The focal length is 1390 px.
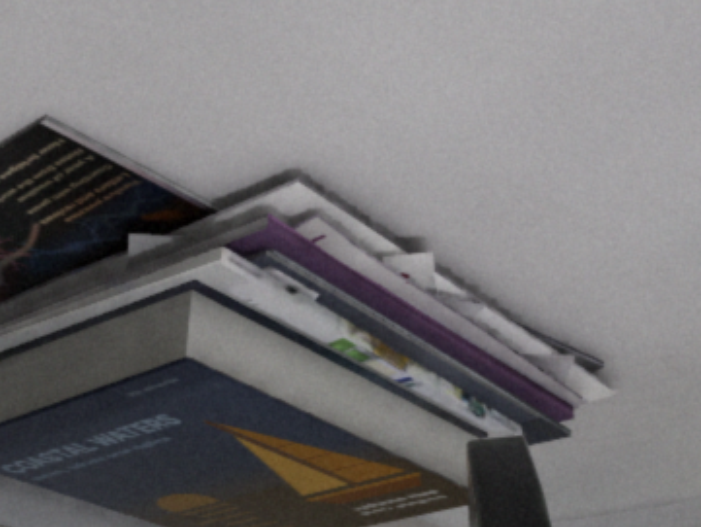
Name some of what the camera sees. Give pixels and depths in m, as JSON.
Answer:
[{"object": "dark grey magazine", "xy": [397, 339], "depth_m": 0.716}, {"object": "thick book", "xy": [245, 419], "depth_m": 0.684}, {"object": "purple magazine", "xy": [263, 230], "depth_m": 0.632}]

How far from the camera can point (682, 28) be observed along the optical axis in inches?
21.38

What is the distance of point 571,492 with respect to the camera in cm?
104.9

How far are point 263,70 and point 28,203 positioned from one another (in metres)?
0.15

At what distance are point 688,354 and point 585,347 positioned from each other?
0.06 metres

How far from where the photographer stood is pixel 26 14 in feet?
1.77

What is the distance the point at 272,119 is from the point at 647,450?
0.48 metres

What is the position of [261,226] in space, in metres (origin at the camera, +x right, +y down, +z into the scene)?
(-0.040, -0.017, 0.633)

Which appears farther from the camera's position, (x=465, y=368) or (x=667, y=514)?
(x=667, y=514)

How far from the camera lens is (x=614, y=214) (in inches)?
26.49

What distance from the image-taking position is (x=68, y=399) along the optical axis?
671 mm

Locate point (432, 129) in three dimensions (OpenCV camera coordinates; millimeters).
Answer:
(36, -58, 607)

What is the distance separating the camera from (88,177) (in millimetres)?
636

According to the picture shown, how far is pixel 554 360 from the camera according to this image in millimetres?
790

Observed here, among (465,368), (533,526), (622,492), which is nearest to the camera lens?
(533,526)

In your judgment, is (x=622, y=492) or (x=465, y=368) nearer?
(x=465, y=368)

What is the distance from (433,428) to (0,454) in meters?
0.23

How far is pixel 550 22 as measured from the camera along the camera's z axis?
54.0cm
